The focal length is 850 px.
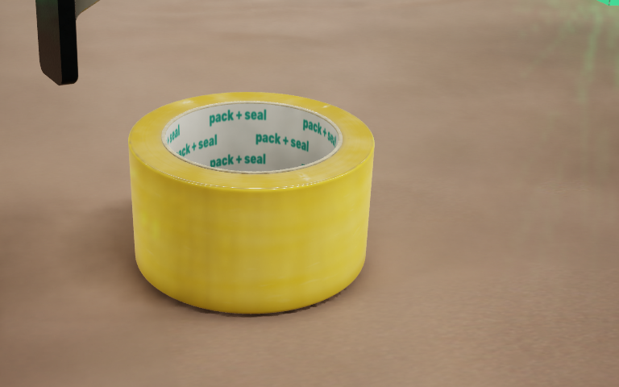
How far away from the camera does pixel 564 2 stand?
2.793 feet

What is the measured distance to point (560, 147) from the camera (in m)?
0.526

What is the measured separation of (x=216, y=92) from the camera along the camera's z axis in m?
0.587

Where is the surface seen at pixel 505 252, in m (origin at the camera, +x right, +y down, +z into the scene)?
(0.094, 0.029, 0.410)

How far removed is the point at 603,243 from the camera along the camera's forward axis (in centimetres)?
42.1

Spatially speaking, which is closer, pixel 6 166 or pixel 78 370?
pixel 78 370

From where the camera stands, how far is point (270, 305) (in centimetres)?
35.3

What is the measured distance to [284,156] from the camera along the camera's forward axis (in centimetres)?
41.9

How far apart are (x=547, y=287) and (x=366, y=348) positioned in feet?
0.322

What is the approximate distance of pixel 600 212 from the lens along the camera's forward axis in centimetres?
45.1

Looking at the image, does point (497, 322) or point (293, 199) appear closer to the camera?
point (293, 199)

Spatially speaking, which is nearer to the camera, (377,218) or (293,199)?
(293,199)

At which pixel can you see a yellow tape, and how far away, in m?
(259, 211), 0.332 m

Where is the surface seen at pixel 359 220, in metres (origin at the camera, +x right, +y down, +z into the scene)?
(0.022, 0.012, 0.367)

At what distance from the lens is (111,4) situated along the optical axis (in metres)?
0.775

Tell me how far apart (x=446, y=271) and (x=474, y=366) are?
6.9 centimetres

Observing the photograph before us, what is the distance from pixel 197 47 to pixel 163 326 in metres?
0.366

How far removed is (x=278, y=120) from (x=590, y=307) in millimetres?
166
